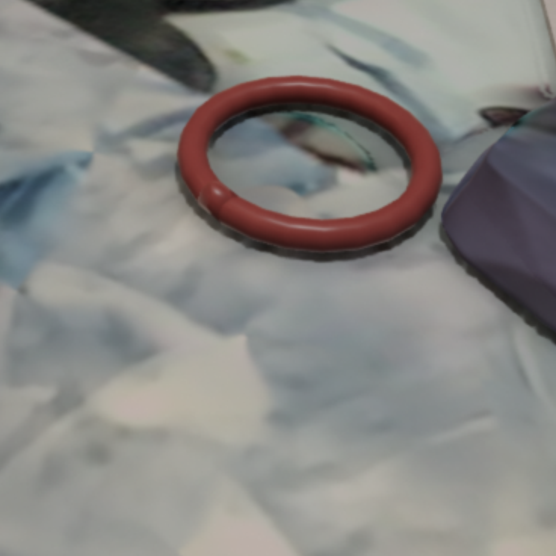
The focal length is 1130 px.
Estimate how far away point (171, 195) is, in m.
0.29
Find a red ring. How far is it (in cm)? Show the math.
Location: (281, 92)
Endpoints: (178, 163), (441, 163)
Size in pixels = 441 − 178 = 263 px
True size ≈ 6.7 cm
Distance from the camera = focal length × true size ÷ size in pixels = 1130 × 6.7 ÷ 263 = 28.8 cm
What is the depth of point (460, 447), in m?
0.23
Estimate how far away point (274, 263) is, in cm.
26.8
